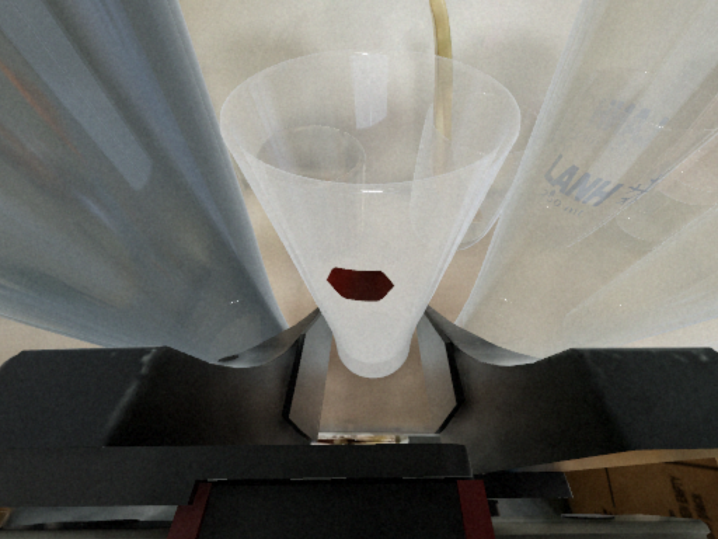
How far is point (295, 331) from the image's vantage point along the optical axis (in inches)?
3.98

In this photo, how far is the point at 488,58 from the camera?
0.609ft

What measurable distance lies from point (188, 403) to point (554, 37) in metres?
0.262

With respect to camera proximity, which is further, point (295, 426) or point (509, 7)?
point (509, 7)

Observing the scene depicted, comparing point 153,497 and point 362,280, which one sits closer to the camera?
point 153,497

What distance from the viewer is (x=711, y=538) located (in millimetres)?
176

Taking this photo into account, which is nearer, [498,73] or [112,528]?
[112,528]

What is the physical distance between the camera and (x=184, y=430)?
0.128ft

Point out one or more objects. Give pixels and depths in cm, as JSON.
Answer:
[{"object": "clear slim glass", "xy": [335, 148], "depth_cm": 9.4}, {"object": "gold spoon", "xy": [443, 32], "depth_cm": 12.6}]

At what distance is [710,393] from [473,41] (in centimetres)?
22.3

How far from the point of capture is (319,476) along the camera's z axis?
2.5 cm

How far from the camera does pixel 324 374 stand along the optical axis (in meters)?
0.125

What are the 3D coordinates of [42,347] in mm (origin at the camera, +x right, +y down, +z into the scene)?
(-118, 32, 105)

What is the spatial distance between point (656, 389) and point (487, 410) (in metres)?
0.038

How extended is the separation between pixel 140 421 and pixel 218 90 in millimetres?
243

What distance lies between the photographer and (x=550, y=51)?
0.590ft

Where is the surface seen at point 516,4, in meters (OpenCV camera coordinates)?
(0.096, -0.152, 0.166)

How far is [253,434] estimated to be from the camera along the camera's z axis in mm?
59
